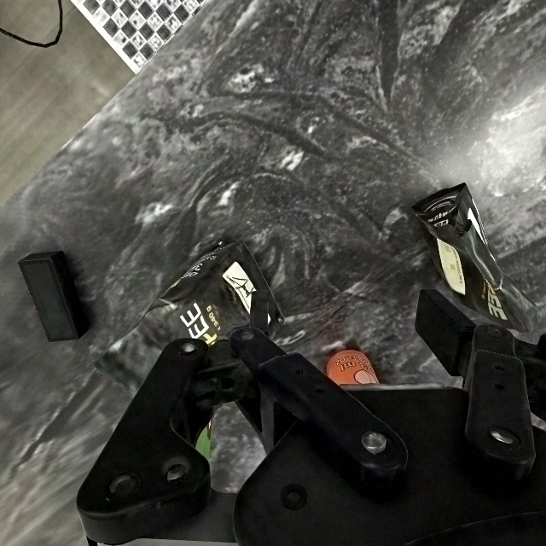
Q: What is the maximum extent of the small black box?
A: 65.7 cm
B: 21.6 cm
C: 37.6 cm
D: 12.3 cm
A: D
Q: What distance separates the small black pouch at (450, 217) from the camera?
A: 24.8 cm
B: 39.5 cm
C: 62.8 cm
D: 99.9 cm
A: B
Q: For the log: distance between the small black box at (49, 272) and the small black pouch at (450, 217)?
A: 49.1 cm
B: 21.1 cm
C: 32.2 cm
A: A
Q: How far off is the small black box from whoever took this picture?
A: 93.5 cm
B: 44.7 cm
C: 21.3 cm
A: B
